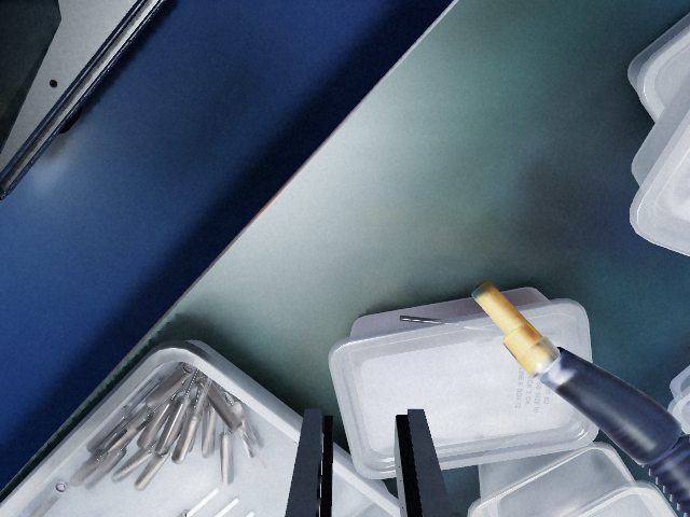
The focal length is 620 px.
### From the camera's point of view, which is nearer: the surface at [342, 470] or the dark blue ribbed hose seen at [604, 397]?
the dark blue ribbed hose seen at [604, 397]

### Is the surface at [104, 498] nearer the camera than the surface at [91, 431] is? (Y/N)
N

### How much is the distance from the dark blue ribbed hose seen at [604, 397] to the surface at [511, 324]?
2.3 inches

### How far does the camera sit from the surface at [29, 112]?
29.8 inches

